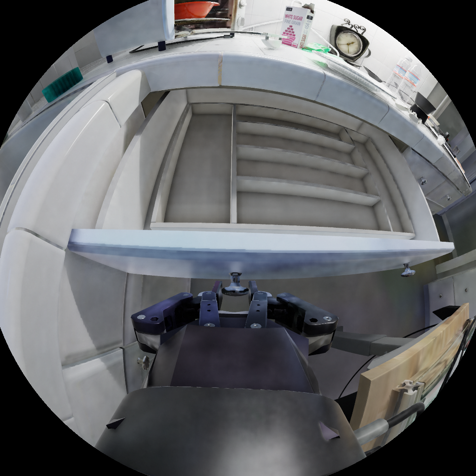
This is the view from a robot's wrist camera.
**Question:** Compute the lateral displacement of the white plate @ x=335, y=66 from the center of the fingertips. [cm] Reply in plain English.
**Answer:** Should be 19.1 cm right.

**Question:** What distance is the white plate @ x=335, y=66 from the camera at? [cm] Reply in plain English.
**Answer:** 18.2 cm or so.

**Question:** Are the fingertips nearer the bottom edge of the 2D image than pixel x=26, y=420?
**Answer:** No.

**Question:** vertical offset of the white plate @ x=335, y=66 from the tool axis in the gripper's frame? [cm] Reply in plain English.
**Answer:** About 38.7 cm up.

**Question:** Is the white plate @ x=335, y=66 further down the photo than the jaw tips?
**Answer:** No.

